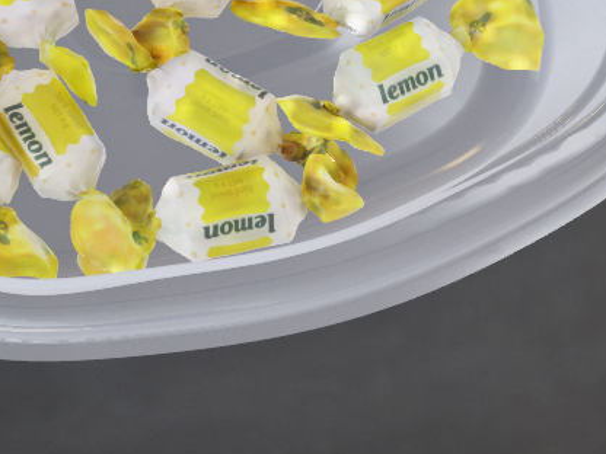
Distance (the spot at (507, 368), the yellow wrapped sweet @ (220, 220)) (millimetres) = 61
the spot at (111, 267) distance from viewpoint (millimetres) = 535
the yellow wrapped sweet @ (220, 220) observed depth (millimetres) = 539
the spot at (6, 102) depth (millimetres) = 543
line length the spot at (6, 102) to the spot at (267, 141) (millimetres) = 48
